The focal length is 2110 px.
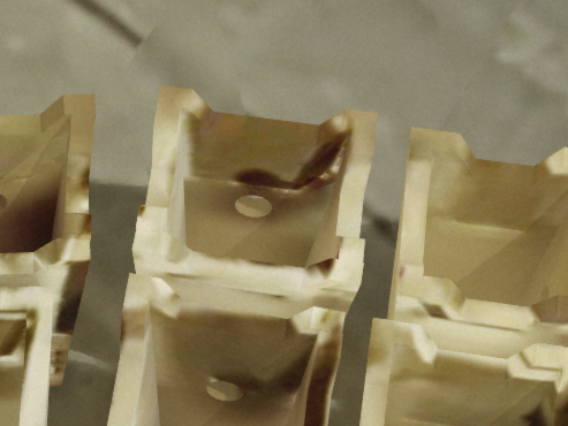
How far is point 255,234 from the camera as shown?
954mm

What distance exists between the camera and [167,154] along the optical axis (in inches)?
34.52

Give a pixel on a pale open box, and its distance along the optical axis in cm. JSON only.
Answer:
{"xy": [242, 362], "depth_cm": 86.6}

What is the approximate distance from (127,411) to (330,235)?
0.125 m

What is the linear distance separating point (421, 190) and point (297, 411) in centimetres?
10.6

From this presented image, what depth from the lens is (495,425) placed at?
88.2cm

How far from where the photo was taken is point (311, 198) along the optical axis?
3.029ft

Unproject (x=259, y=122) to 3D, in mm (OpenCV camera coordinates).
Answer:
(-10, -38, 890)

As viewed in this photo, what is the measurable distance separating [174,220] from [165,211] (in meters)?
0.042

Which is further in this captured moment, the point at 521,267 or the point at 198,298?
the point at 521,267

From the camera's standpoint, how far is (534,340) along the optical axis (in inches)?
34.27

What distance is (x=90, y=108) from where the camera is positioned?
2.858 feet

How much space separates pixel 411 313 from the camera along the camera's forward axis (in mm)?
861

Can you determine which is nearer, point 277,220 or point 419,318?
point 419,318

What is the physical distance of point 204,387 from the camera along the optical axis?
891 mm

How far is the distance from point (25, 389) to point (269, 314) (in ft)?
0.378

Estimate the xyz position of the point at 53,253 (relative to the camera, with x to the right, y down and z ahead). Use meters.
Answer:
(-0.092, 0.016, 0.842)

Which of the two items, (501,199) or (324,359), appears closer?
(324,359)
